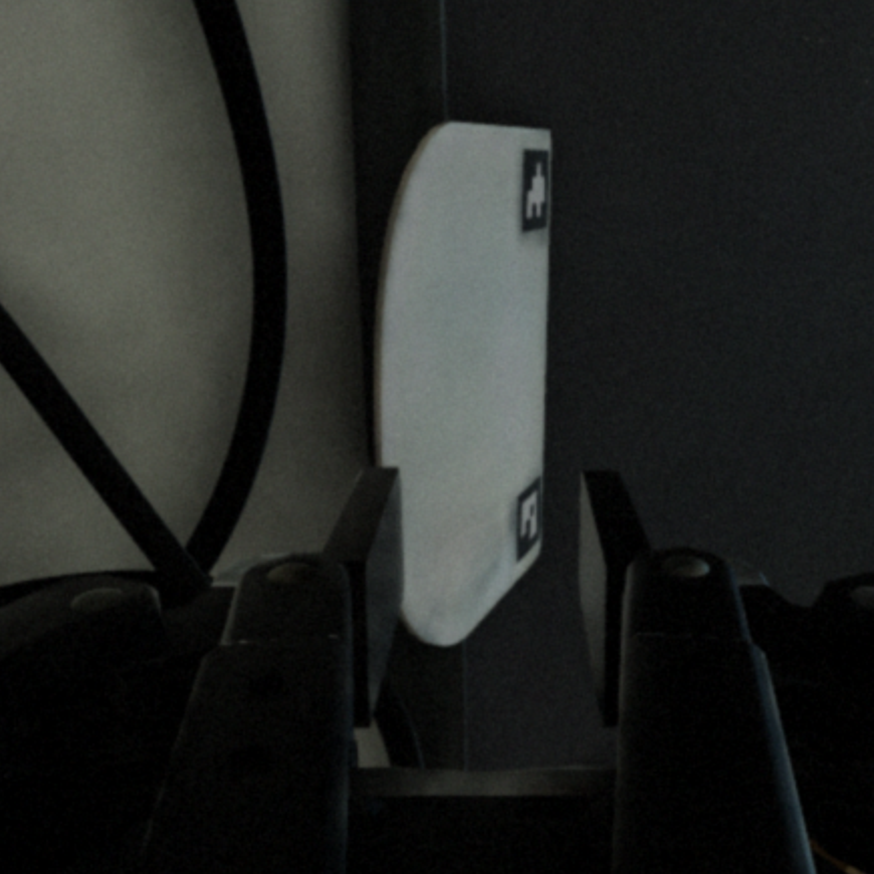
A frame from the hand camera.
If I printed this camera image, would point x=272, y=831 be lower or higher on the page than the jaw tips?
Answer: Lower.
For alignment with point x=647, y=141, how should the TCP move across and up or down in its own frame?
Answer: Right: 4 centimetres / up: 6 centimetres.
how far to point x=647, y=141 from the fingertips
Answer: 16 centimetres.
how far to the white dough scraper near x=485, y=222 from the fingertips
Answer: 9 centimetres.
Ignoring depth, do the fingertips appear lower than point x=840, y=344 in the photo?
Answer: Yes.
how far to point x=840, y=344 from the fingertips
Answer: 27 centimetres.
